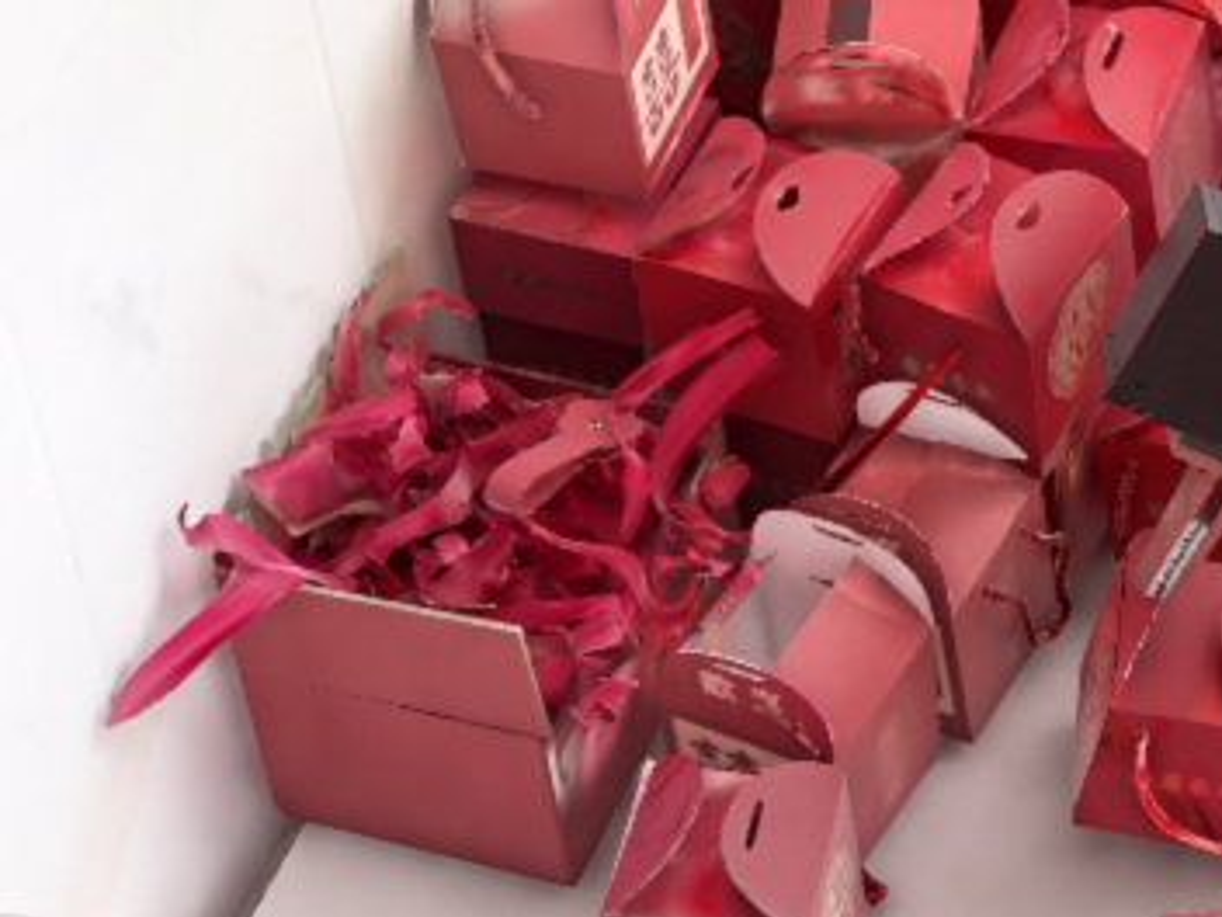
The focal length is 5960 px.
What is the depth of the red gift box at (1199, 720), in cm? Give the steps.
True span ≈ 12.4 cm
Endpoints: (1190, 846), (1211, 562)
Span in the image = sqrt((1211 - 1190)^2 + (846 - 562)^2) = 285 px
Depth = focal length * true span / span in the image = 5960 * 12.4 / 285 = 259.3 cm
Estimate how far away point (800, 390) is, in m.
2.65
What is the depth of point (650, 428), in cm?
266.0
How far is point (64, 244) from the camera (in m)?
2.37
